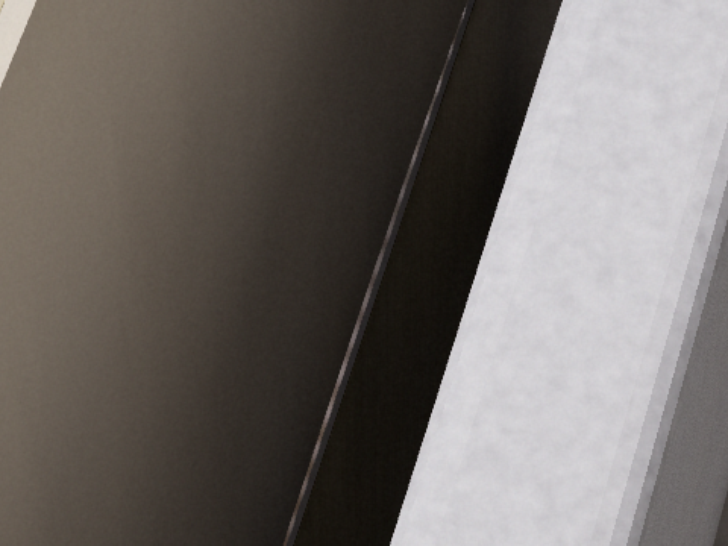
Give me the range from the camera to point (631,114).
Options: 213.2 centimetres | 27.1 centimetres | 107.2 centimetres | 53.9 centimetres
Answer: 53.9 centimetres
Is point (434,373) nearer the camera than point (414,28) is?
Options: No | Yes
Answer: No
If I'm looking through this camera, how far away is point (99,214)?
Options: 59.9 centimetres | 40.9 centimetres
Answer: 59.9 centimetres
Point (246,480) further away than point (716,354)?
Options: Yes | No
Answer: Yes
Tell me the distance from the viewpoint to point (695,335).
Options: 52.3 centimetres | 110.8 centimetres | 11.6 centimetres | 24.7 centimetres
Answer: 52.3 centimetres
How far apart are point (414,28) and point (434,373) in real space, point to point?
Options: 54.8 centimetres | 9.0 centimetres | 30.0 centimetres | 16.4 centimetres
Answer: 30.0 centimetres
